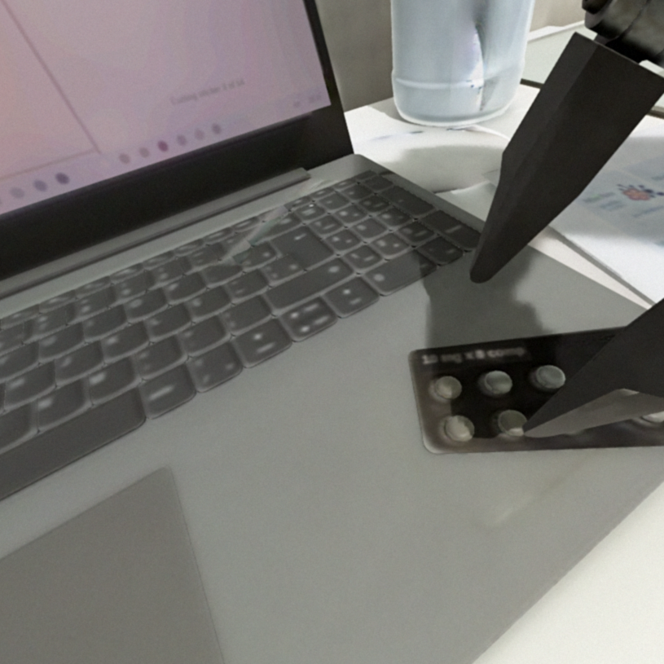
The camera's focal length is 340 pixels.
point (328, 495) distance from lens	10 cm
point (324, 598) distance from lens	8 cm
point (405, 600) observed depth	8 cm
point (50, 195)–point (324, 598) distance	24 cm
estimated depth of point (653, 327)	5 cm
